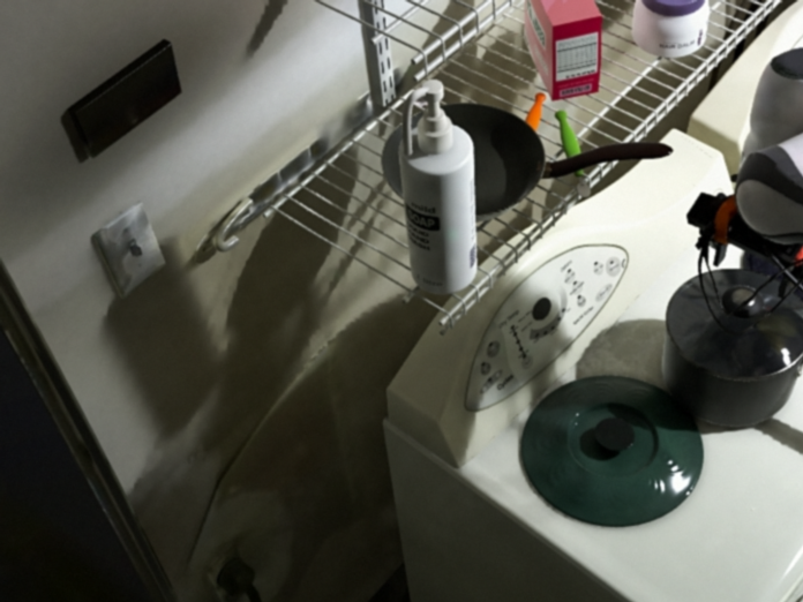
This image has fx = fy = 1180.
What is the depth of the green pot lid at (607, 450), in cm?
158.6
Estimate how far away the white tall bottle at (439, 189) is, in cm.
126.2
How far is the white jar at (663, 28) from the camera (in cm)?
160.5
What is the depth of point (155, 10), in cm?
123.5
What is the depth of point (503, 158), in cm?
153.2
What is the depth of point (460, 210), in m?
1.29
